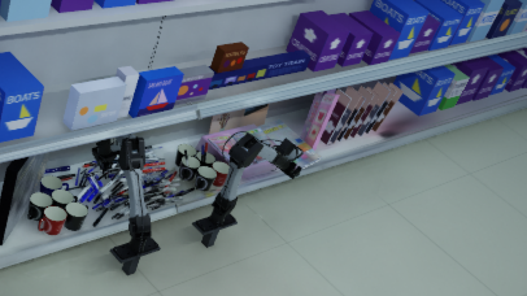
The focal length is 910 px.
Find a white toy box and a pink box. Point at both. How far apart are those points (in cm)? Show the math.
White toy box: pixel (110, 92), depth ≈ 347.2 cm
Pink box: pixel (318, 120), depth ≈ 467.5 cm
Gap across the image ≈ 95.9 cm
Depth gap = 467.5 - 347.2 = 120.3 cm
Distance = √(gap across the image² + depth gap²) = √(95.9² + 120.3²) = 153.8 cm
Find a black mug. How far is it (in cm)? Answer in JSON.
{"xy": [190, 172], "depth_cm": 419.9}
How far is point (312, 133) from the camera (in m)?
4.728
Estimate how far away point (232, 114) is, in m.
4.552
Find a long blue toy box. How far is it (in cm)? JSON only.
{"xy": [249, 69], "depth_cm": 411.1}
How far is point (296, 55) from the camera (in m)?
4.340
